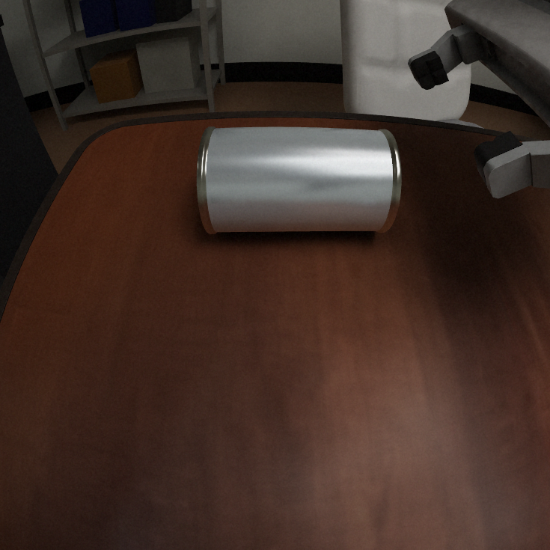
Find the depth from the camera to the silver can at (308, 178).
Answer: 0.129 m
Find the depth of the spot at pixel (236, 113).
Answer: 0.239 m
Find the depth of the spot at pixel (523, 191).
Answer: 0.191 m
